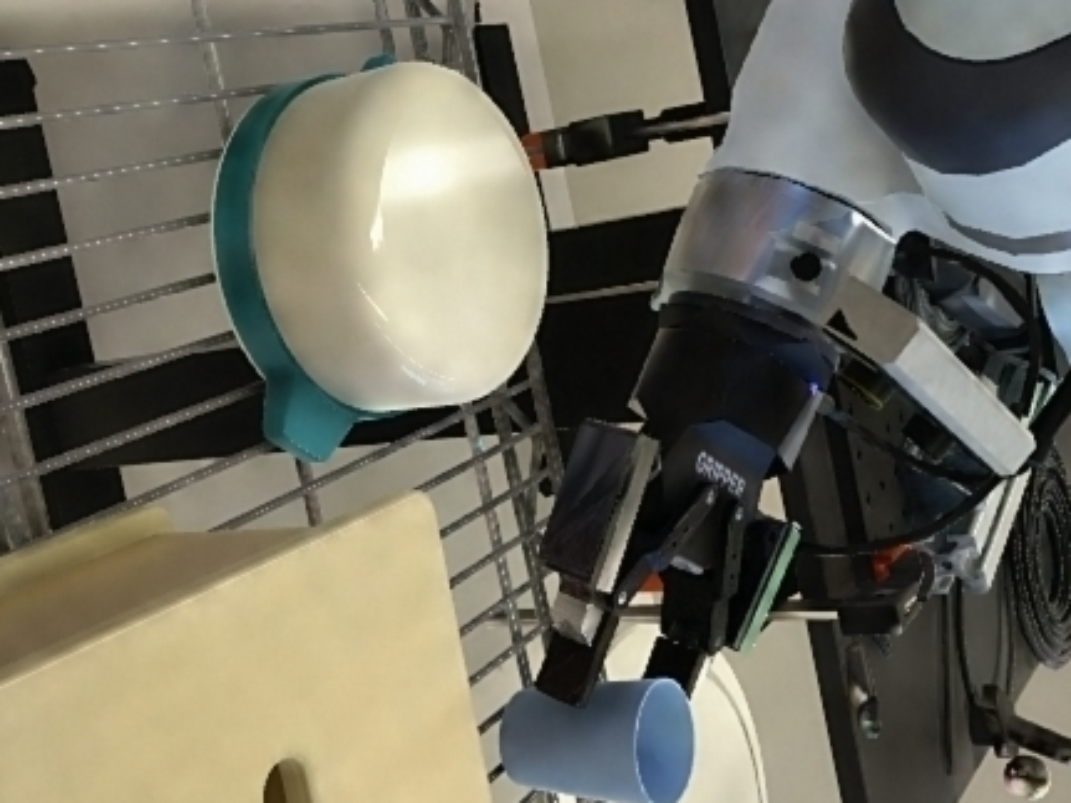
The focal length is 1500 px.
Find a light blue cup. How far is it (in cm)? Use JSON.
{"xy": [644, 732], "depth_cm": 61.1}
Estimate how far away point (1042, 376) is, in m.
1.00
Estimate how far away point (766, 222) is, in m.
0.60
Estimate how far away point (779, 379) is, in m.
0.60
